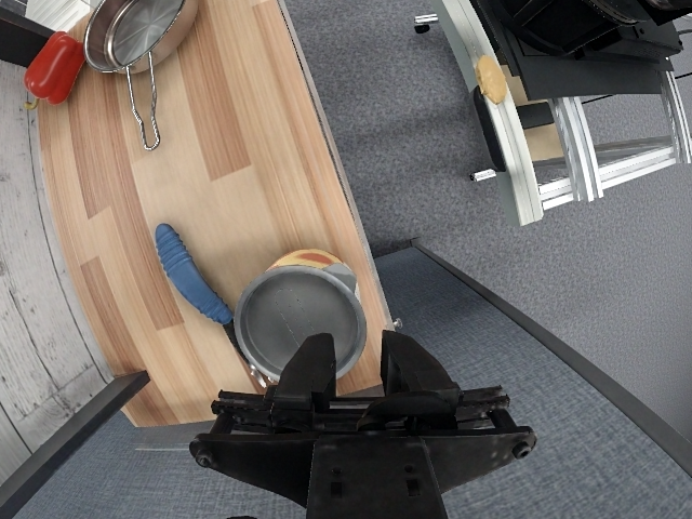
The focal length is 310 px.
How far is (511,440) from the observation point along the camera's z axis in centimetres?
6.8

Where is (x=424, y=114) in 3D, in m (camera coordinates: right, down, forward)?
(0.205, -0.381, 0.735)

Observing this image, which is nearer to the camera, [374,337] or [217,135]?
[217,135]

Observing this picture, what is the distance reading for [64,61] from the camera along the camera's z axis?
0.137 metres

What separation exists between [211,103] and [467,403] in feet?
0.716

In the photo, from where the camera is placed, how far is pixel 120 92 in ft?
0.563

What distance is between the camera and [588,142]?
0.177 meters

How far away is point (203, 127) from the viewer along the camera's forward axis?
0.591ft

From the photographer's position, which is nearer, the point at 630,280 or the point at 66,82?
the point at 66,82

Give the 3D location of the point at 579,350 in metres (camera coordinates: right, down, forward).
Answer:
(0.852, 0.334, 0.879)

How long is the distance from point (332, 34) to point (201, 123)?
73.0cm

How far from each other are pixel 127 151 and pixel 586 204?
3.649 feet

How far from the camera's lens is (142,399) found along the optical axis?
0.223 metres

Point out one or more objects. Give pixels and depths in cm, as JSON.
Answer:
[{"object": "orange-tan oval block", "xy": [489, 87], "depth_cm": 16.7}, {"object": "red bell pepper", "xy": [66, 61], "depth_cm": 13.9}, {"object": "fork", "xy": [168, 251], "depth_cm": 18.2}, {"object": "silver metal pan", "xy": [149, 38], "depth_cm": 16.2}]

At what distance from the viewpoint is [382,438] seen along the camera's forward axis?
0.219 feet

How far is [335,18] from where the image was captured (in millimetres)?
678

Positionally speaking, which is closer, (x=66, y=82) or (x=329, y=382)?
(x=329, y=382)

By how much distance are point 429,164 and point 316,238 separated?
656 millimetres
